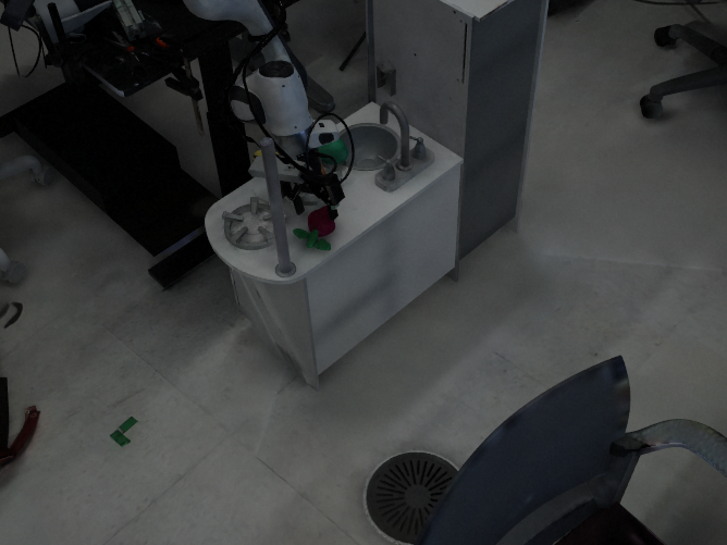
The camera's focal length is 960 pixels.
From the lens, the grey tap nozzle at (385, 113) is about 2.14 metres away.
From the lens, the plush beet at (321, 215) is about 2.04 metres away.
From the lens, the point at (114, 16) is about 2.17 metres away.
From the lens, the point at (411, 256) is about 2.30 metres away.
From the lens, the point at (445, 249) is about 2.41 metres away.
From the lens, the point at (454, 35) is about 1.99 metres away.
